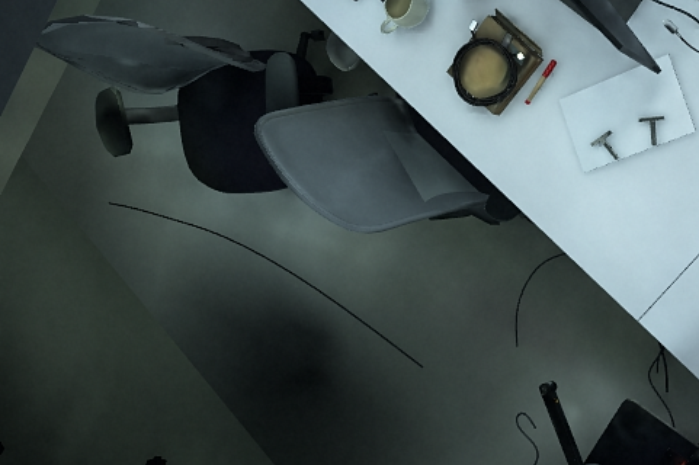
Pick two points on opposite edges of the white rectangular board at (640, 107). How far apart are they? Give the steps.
Physical size ≈ 29.1 cm
Edge pixels: (571, 133), (682, 92)
Size in pixels = √((682 − 571)² + (133 − 92)²) = 118 px
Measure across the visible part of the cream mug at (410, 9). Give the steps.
Physical size ≈ 12.0 cm
Edge pixels: (383, 9), (428, 9)
Size in pixels = 428 − 383 = 45 px
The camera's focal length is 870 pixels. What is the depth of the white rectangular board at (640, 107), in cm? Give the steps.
Depth = focal length × physical size ÷ size in pixels = 870 × 29.1 ÷ 118 = 214.6 cm
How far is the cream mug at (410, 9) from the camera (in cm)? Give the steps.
Depth = focal length × physical size ÷ size in pixels = 870 × 12.0 ÷ 45 = 232.0 cm
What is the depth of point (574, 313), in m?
3.013
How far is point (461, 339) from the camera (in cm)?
322.5
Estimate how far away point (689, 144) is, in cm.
206.5
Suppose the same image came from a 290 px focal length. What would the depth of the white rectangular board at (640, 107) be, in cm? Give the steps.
Depth = focal length × physical size ÷ size in pixels = 290 × 29.1 ÷ 118 = 71.5 cm
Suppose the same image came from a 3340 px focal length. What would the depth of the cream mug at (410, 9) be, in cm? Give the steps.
Depth = focal length × physical size ÷ size in pixels = 3340 × 12.0 ÷ 45 = 890.7 cm
